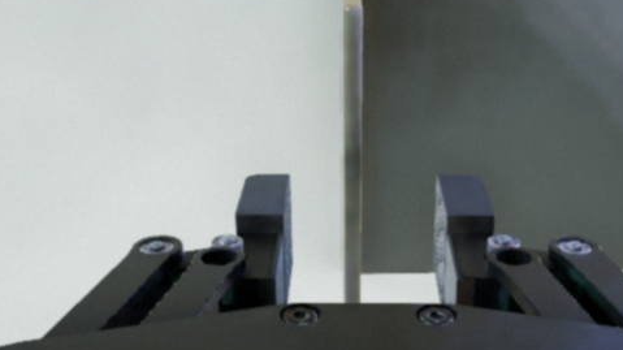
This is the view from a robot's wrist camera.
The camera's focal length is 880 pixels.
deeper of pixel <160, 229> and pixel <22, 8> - Pixel <160, 229>.
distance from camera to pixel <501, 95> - 18.2 centimetres.
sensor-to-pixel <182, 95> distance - 18.4 centimetres.
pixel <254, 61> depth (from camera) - 18.0 centimetres.
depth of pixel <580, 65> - 17.8 centimetres.
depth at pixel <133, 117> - 18.7 centimetres.
